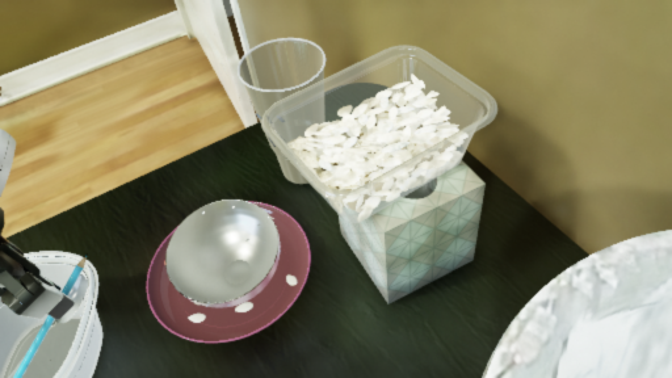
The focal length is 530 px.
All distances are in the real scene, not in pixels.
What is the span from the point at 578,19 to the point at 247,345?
17.63 inches

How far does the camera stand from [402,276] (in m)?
0.546

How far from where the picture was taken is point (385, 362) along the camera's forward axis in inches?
20.92

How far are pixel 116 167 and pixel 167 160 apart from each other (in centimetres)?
17.5

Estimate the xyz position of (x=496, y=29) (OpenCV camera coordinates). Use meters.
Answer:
(0.172, -0.170, 0.569)

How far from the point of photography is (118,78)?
2.146 meters

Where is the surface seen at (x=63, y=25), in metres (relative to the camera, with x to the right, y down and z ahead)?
(-1.053, -0.632, 2.061)

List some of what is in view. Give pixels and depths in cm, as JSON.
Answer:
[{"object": "clear plastic box", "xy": [361, 76], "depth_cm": 53.0}, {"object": "tissue box", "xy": [427, 225], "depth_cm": 50.3}, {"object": "bowl", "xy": [244, 235], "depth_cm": 62.1}, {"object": "blue pencil", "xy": [36, 345], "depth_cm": 53.4}]

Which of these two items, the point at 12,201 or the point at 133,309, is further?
the point at 12,201

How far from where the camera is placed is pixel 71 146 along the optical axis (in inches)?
74.56

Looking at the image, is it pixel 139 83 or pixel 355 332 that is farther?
pixel 139 83

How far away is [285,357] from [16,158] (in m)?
1.739

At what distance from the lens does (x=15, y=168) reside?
6.054ft

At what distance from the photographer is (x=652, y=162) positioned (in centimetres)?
46.9

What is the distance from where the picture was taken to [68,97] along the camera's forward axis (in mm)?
2091

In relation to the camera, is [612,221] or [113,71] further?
[113,71]

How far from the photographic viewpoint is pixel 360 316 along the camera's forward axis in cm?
56.7

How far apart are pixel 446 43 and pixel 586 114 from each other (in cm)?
21.1
